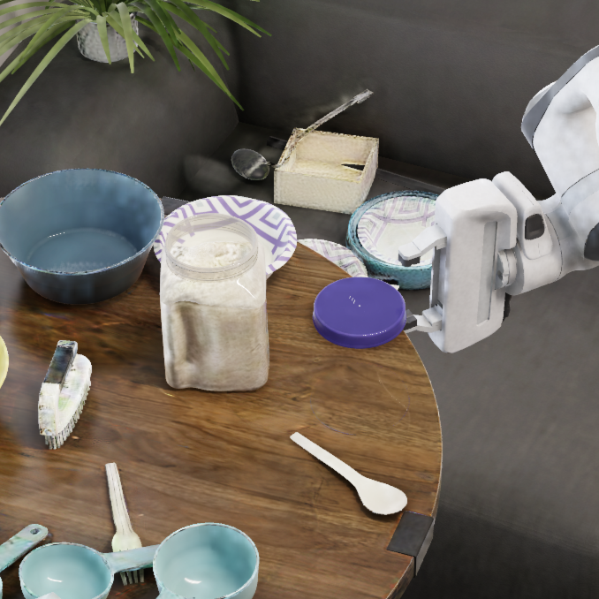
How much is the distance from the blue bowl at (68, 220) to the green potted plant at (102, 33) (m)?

0.9 metres

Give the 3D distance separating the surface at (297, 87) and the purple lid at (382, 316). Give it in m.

1.3 metres

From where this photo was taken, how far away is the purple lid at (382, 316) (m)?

2.1 metres

